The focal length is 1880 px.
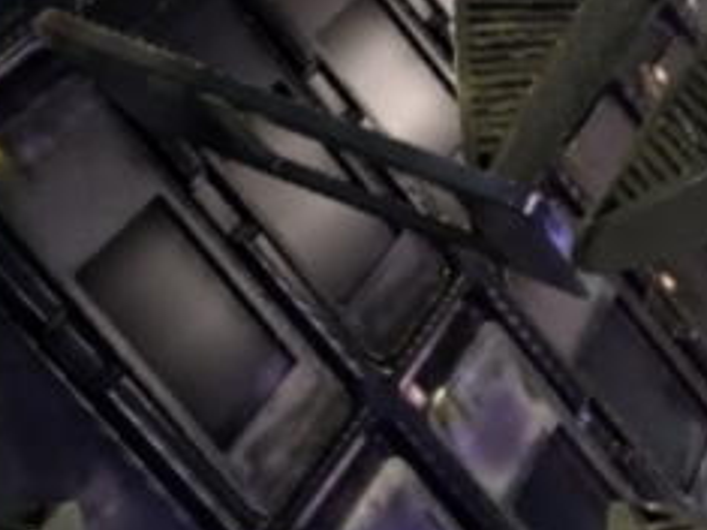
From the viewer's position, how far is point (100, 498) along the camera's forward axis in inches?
16.22

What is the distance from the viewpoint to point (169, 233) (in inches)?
18.18

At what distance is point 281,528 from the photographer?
1.429 ft

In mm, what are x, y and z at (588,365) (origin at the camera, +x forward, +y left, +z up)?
(561, -70, -30)

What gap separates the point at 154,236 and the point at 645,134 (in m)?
0.161

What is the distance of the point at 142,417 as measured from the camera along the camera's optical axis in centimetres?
42.1

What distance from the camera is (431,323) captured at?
1.661 feet

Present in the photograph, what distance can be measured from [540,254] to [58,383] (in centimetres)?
13.3

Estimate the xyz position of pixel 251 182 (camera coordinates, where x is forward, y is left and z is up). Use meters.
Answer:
(0.491, 0.027, 0.022)

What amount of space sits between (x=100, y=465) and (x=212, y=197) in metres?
0.086

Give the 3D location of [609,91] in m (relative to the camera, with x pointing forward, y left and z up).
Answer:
(0.635, -0.087, 0.059)

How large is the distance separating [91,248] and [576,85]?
0.435 feet

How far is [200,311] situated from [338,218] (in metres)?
0.066

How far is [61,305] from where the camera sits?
0.419 meters

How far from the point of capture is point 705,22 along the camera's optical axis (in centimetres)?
70.3

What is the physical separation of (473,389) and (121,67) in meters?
0.194

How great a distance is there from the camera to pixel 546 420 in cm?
52.9

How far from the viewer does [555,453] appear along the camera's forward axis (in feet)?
1.743
